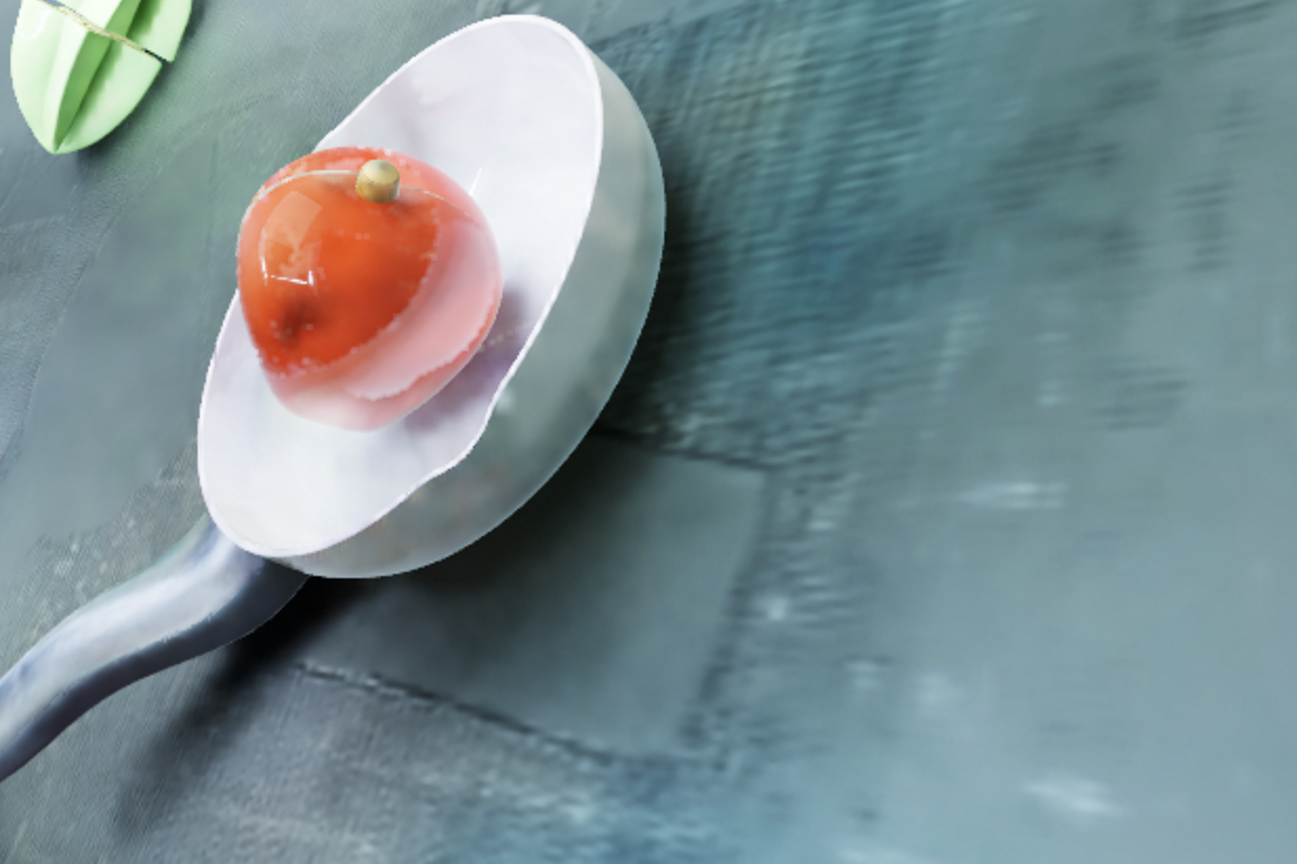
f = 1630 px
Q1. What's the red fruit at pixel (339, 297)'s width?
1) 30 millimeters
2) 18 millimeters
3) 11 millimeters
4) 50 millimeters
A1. 4) 50 millimeters

